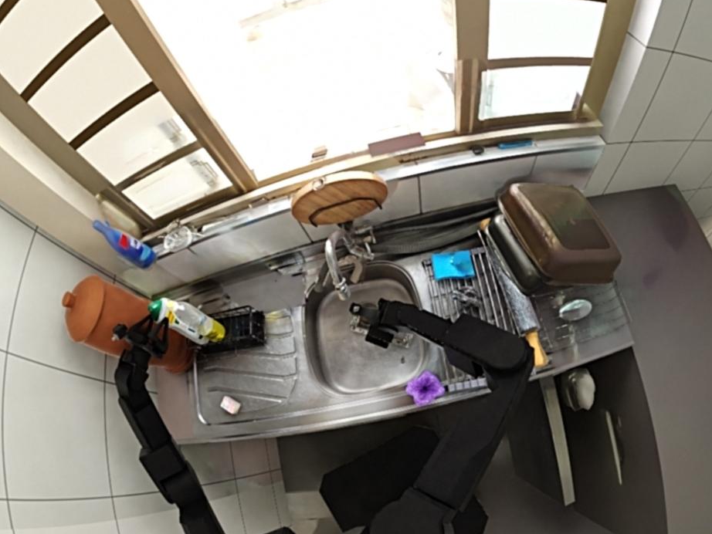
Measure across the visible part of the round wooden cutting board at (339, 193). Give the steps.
Real span ≈ 21.7 cm
Opposite edges: (290, 207), (385, 181)
Apparent span = sqrt((385 - 290)^2 + (207 - 181)^2) = 98 px
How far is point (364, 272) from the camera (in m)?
1.007
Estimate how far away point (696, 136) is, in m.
0.678
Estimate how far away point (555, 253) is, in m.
0.679
